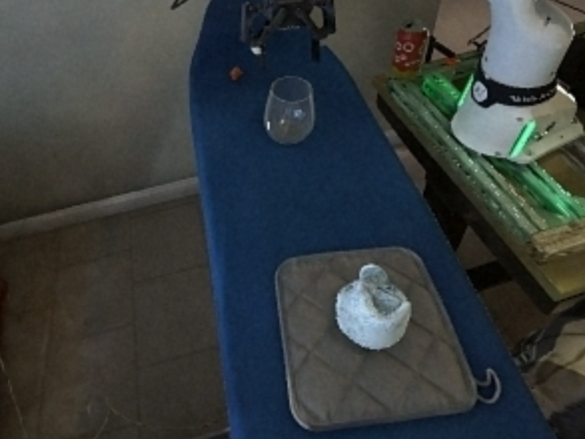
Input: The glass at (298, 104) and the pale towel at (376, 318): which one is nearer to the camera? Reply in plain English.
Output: The pale towel is nearer the lens.
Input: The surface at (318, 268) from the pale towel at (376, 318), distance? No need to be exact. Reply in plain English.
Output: Roughly 14 cm.
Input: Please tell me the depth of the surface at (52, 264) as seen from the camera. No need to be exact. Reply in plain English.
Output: I'd estimate 168 cm.
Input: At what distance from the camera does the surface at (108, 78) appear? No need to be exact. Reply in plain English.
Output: Estimated at 131 cm.
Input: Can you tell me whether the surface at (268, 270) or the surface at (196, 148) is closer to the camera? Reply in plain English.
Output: It looks like the surface at (268, 270) is nearer.
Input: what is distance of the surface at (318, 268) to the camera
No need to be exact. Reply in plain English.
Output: Approximately 61 cm.
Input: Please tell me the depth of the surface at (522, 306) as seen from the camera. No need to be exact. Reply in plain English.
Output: The depth is 157 cm.
